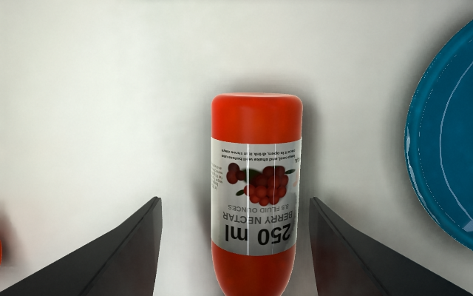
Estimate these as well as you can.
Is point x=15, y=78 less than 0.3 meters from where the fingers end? Yes.
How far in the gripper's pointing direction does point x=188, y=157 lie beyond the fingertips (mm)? 23 millimeters.
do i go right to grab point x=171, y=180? No.
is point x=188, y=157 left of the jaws Yes.
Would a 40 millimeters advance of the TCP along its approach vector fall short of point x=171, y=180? No.
